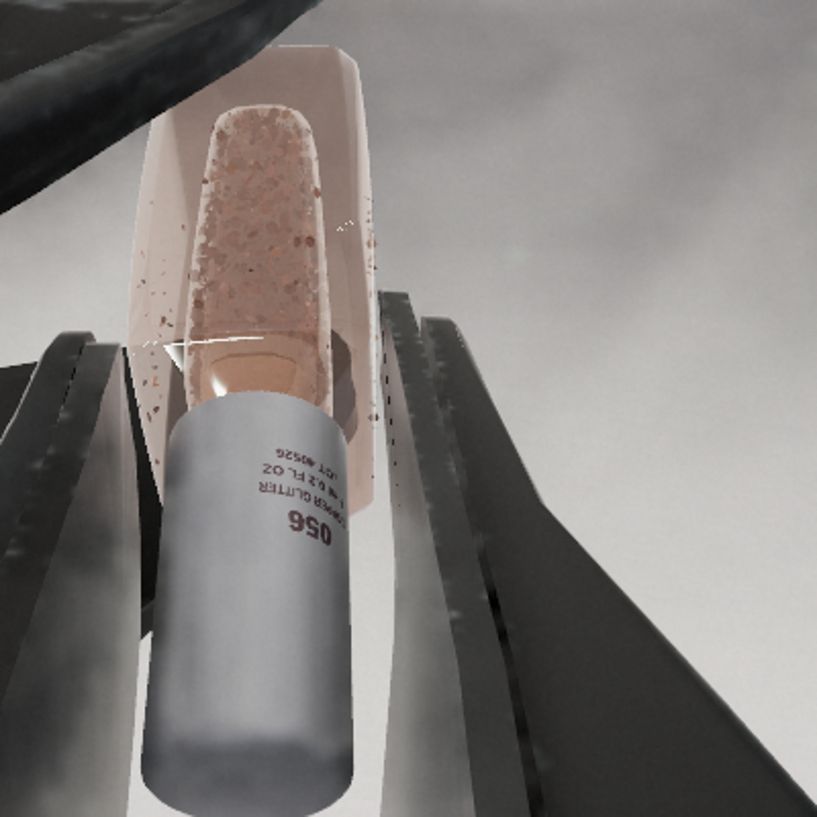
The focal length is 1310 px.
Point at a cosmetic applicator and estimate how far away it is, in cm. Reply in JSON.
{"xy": [246, 717], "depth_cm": 8.4}
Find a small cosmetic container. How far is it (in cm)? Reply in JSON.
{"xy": [229, 215], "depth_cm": 10.7}
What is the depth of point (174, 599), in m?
0.09
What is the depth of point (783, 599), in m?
0.26
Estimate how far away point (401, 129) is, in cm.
17.5
